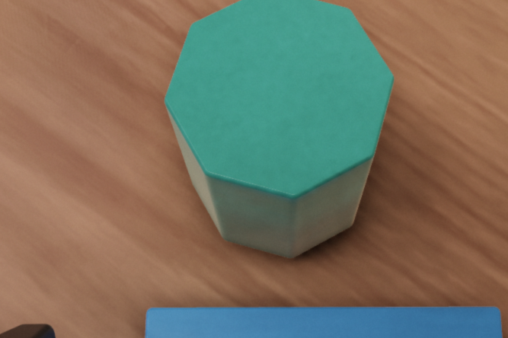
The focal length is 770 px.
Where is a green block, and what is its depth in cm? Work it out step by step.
Location: (285, 68)
Edges: (166, 91), (376, 149)
Apparent span = √((376 - 166)² + (149 - 91)²) = 218 px
True span ≈ 3.5 cm
Depth = focal length · true span / apparent span = 770 · 3.5 / 218 = 12.4 cm
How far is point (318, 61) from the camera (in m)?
0.126
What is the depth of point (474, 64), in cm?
17.3
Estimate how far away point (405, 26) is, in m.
0.175
